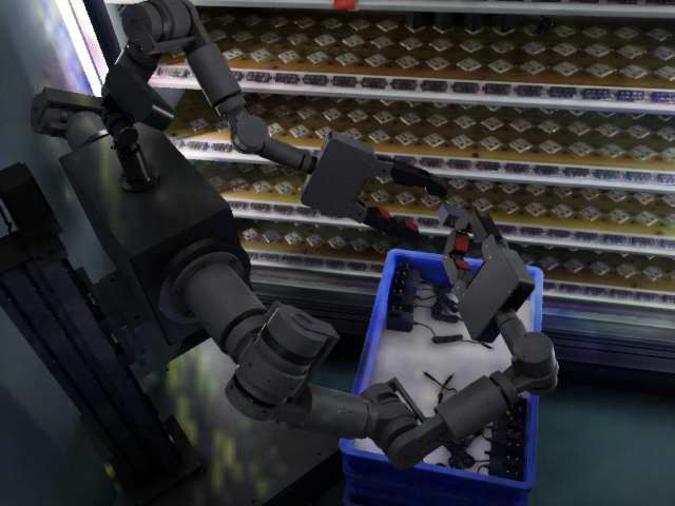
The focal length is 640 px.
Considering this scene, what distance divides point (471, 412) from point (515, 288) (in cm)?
27.9

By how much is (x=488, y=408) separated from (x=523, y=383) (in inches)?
3.13

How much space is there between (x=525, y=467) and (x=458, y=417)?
43.6 cm

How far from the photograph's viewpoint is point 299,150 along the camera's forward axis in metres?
1.404

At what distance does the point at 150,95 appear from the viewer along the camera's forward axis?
3.155 feet

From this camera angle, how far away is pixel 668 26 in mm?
1641

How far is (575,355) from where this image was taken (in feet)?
6.531

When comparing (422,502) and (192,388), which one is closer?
(422,502)

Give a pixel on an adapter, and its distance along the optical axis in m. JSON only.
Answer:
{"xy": [445, 212], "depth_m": 1.509}

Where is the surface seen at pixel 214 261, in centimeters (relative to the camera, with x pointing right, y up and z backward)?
(-19.6, -1.4, -103.1)

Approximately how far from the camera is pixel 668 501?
1.880 m

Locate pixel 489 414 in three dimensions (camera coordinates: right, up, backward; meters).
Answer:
(0.258, -0.274, -1.090)

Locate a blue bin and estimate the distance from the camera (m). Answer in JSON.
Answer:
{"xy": [371, 466], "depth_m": 1.491}

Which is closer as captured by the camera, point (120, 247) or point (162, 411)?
point (120, 247)

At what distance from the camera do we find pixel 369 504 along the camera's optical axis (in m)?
1.699

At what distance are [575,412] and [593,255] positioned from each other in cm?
51.2

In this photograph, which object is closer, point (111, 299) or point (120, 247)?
point (120, 247)

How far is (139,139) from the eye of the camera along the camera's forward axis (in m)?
1.184

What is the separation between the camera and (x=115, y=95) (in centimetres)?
101.3
